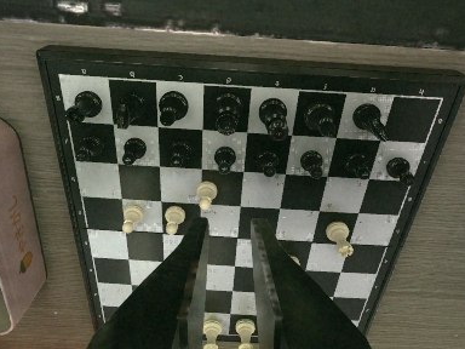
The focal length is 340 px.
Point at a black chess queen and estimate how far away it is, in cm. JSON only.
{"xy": [229, 99], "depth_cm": 22.1}
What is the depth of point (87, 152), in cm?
23.3
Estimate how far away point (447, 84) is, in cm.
22.1
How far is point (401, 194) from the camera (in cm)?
26.3
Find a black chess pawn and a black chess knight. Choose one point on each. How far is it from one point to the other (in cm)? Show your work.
Black chess pawn: pixel (269, 160), depth ≈ 24.0 cm
Black chess knight: pixel (137, 107), depth ≈ 22.4 cm
Gap in the image plane ≈ 9.6 cm
Depth gap = 24.0 - 22.4 = 1.6 cm
Straight-line distance = √(gap in the image plane² + depth gap²) = √(9.6² + 1.6²) = 9.7 cm
